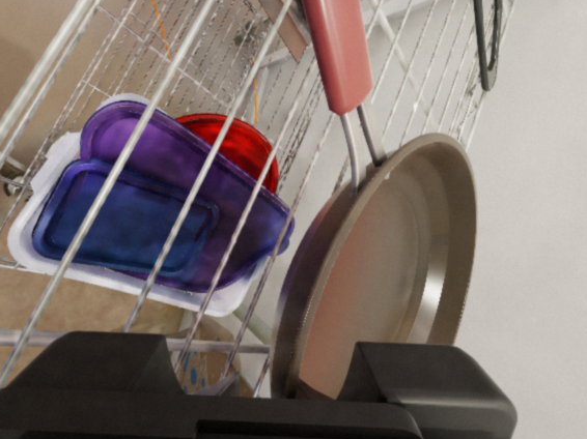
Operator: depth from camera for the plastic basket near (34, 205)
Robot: 196 mm
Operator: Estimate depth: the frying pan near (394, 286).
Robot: 259 mm
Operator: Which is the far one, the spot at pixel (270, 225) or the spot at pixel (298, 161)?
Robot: The spot at pixel (298, 161)
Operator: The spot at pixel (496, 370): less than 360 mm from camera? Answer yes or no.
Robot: No
